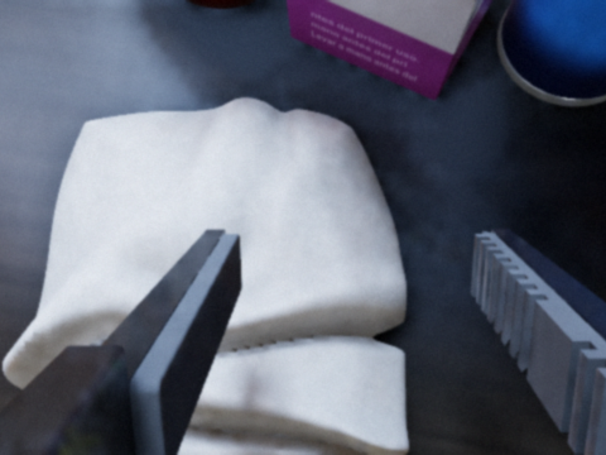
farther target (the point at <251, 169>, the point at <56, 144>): point at <56, 144>
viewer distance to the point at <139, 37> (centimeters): 18.6
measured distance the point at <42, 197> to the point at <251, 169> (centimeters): 6.8
